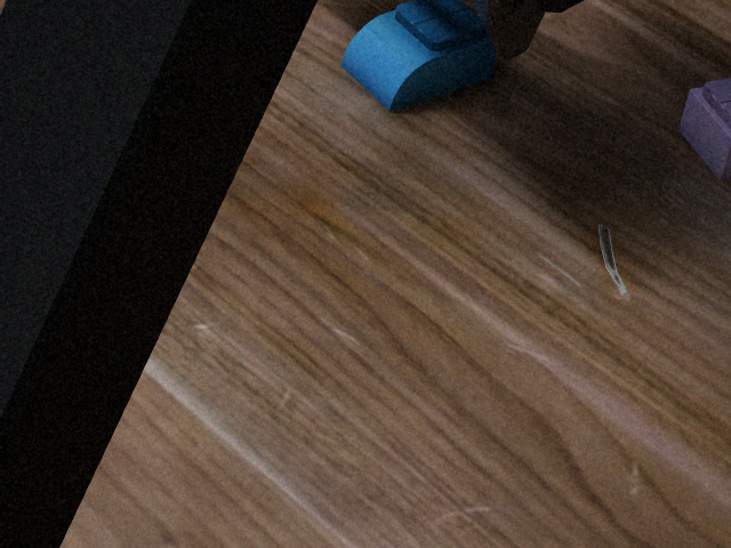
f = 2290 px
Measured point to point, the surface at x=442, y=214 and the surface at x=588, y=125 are 0.084 m apart.
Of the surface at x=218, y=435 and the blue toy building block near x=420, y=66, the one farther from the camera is the blue toy building block near x=420, y=66.
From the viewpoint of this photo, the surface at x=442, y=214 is 0.796 m away.
